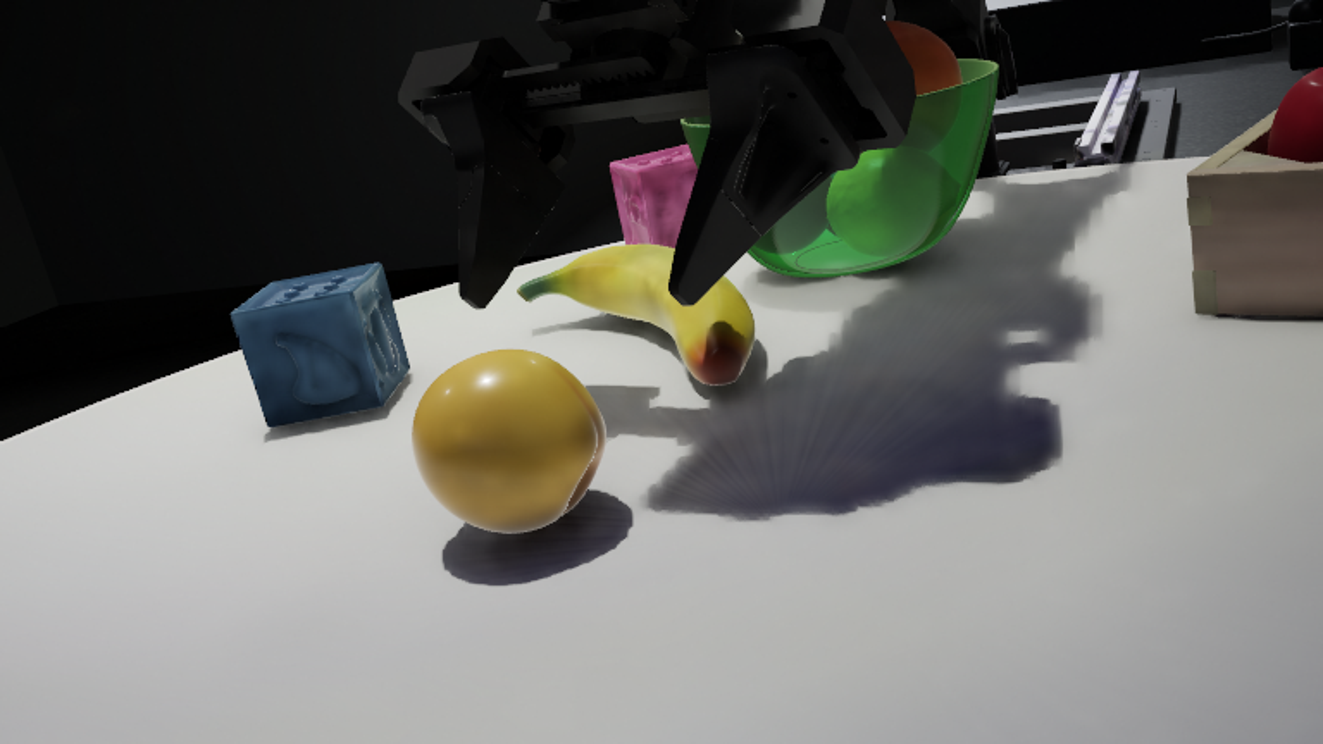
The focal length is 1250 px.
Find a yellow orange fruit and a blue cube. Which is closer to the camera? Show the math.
Yellow orange fruit: pixel (498, 445), depth ~ 36.0 cm
Blue cube: pixel (331, 343), depth ~ 54.1 cm
Comparison: 36.0 < 54.1
Closer: yellow orange fruit
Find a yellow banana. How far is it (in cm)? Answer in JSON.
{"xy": [607, 278], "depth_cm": 58.3}
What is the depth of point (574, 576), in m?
0.355
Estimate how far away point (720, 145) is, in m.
0.387
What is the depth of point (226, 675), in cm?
34.0
